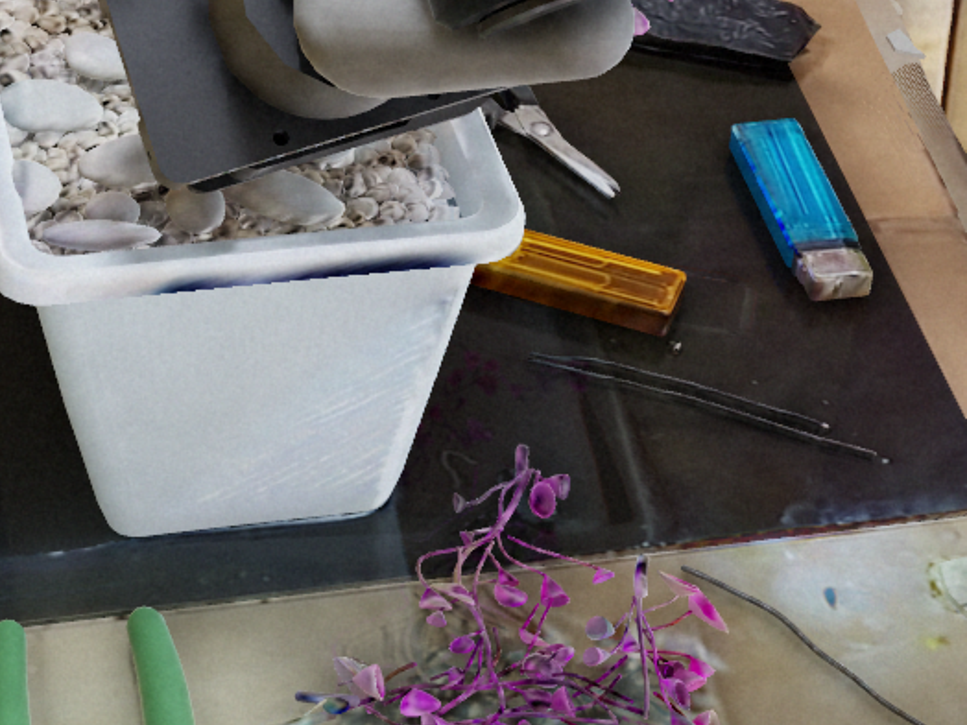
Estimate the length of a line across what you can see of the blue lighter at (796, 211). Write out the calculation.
Actual size ≈ 2.5 cm
Edge pixels: (767, 226), (833, 193)
Size in the image = √((833 - 767)² + (226 - 193)²) = 74 px
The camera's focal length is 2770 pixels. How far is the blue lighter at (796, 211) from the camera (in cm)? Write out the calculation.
Depth = focal length × actual size / size in the image = 2770 × 2.5 / 74 = 93.6 cm
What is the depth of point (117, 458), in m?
0.804
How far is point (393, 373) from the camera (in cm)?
79.6
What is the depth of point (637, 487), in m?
0.854
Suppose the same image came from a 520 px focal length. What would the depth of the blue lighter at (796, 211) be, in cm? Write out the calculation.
Depth = focal length × actual size / size in the image = 520 × 2.5 / 74 = 17.6 cm
